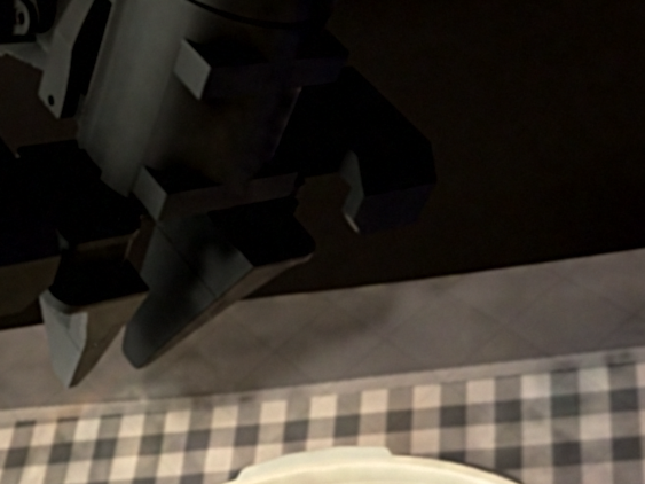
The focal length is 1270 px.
From where the picture was taken, point (353,195) is about 402 millimeters away.
Point (301,317) lies at a distance from point (563,478) of about 136 millimeters.
Looking through the camera, point (563,478) is about 447 millimeters away.
The estimated distance from point (93,138) to point (353,195) is 89 millimeters.
From the viewpoint of this photo, point (93,138) is 356 millimeters away.
Point (301,317) lies at roughly 531 millimeters from the camera.
